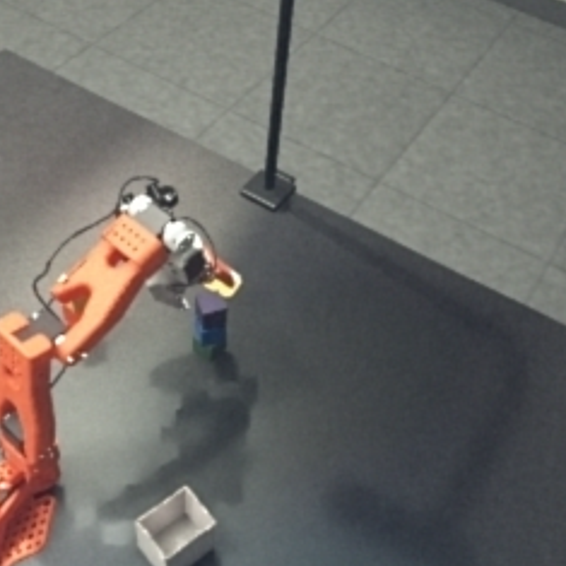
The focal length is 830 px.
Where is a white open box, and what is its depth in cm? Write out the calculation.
Position in the image: (160, 535)
Edge pixels: (145, 556), (206, 510)
Apparent size = √((206 - 145)² + (556 - 510)²) = 76 px
Real size ≈ 7.1 cm
Distance from the camera = focal length · real size / apparent size = 830 · 7.1 / 76 = 77.5 cm
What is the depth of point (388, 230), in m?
2.165
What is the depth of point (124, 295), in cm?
71.3
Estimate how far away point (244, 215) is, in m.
1.121
